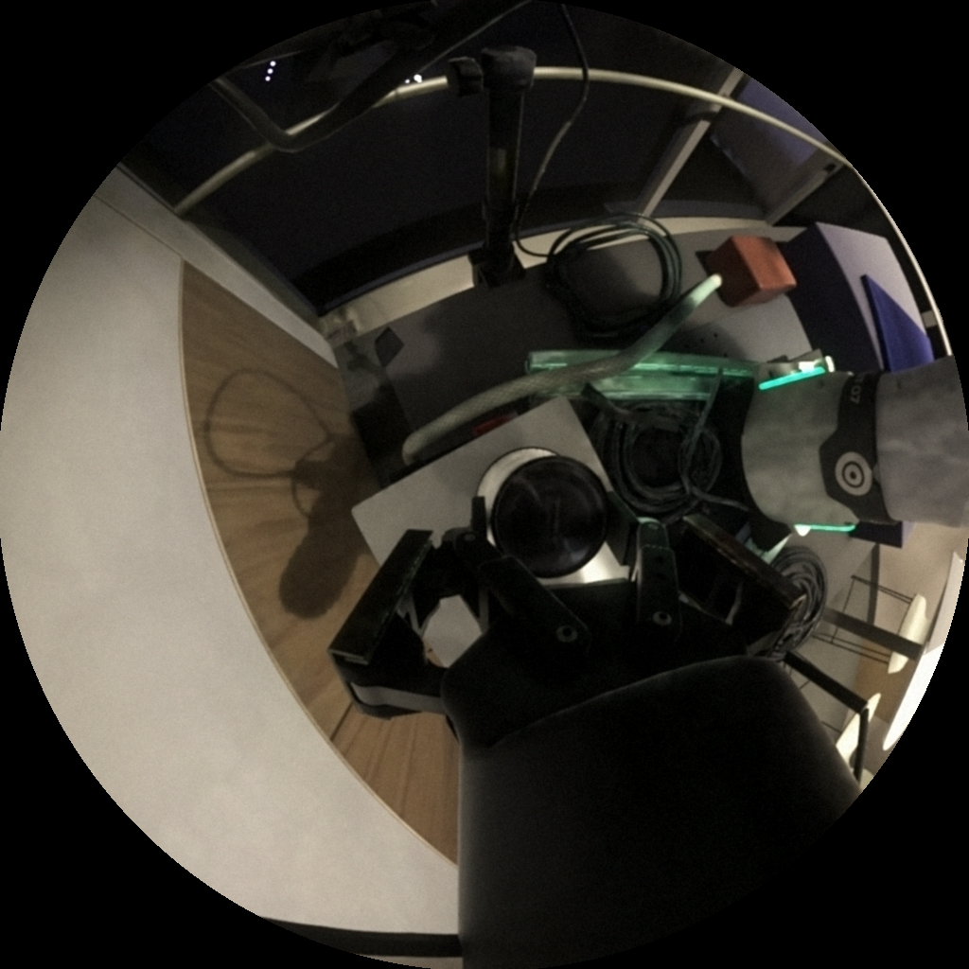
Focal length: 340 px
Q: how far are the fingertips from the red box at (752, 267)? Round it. approximately 0.38 m
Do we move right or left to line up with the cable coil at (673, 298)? right
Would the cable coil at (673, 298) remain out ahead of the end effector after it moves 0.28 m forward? no
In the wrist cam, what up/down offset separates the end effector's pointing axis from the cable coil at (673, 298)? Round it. up 0.15 m
